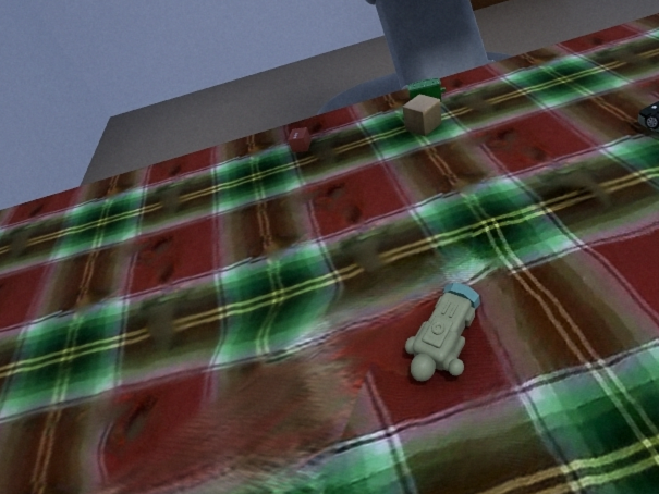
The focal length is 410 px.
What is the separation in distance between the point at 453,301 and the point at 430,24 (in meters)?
0.704

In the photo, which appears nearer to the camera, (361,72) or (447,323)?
(447,323)

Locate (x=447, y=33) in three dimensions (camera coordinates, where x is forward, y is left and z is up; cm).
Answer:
(76.0, -22.3, 40.3)

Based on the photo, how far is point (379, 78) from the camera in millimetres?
1090

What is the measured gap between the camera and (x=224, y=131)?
5.474ft

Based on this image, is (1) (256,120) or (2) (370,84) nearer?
(2) (370,84)

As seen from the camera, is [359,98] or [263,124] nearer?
[359,98]

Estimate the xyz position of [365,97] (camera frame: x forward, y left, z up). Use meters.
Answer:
(1.024, -0.091, 0.374)

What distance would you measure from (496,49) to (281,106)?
894 mm

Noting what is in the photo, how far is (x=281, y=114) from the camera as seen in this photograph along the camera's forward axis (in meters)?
1.650

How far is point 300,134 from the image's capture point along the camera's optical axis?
16.28 inches

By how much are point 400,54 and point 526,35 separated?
46.15 inches

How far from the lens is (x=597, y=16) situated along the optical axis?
1587mm

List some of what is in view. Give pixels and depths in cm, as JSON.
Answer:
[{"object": "beige cube", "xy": [426, 108], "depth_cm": 37.0}]

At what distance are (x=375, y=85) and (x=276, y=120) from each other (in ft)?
2.164

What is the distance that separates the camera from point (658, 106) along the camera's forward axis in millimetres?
307

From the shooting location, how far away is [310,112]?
160.3 centimetres

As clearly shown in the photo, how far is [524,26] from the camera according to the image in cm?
168.1
